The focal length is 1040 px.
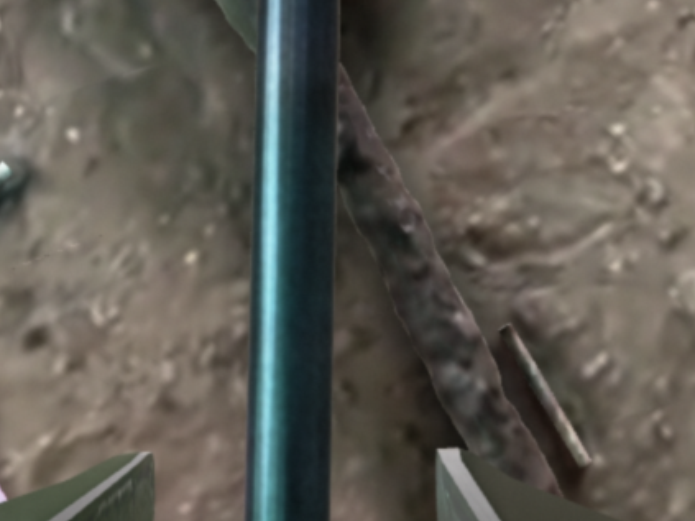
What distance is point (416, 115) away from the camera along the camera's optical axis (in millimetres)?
267

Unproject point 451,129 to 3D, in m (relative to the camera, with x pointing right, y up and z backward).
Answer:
(0.027, 0.034, -0.267)

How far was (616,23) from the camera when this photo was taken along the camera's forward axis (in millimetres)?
271

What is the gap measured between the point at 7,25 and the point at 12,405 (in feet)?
0.309

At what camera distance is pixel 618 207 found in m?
0.262

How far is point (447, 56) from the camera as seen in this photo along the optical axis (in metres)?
0.269

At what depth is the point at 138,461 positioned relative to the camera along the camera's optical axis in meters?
0.177

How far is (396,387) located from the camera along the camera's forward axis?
0.253 m

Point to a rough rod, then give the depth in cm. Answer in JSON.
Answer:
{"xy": [383, 201], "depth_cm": 24.4}

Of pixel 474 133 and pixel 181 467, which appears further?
pixel 474 133

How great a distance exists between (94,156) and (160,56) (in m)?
0.030

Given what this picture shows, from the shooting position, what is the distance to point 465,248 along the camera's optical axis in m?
0.259

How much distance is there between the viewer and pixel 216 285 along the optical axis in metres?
0.253

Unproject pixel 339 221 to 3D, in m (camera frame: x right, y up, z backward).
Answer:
(-0.002, 0.010, -0.259)

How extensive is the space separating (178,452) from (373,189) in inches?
3.04

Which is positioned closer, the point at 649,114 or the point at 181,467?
the point at 181,467

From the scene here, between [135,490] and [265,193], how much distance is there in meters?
0.076

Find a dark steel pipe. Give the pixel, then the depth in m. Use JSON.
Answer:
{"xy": [291, 184], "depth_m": 0.222}
